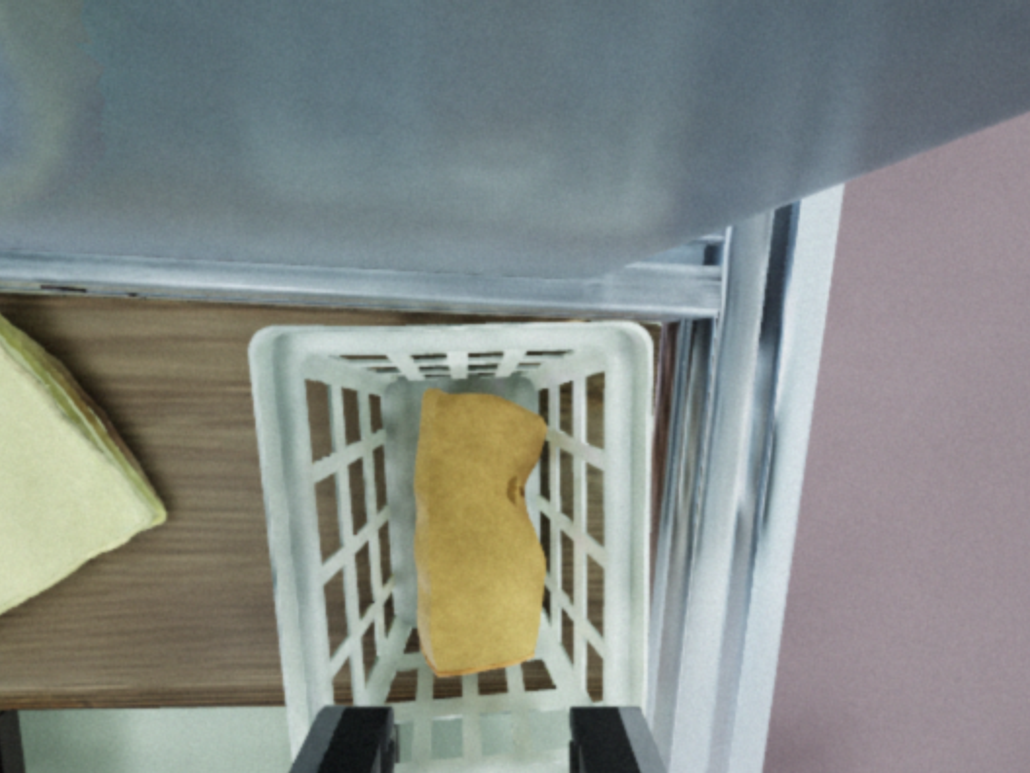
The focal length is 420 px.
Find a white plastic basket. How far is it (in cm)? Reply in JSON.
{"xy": [627, 440], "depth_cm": 12.2}
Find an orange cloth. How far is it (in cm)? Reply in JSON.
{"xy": [459, 619], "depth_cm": 13.9}
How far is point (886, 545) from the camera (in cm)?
35.0
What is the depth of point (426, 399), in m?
0.15
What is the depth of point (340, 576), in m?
0.18
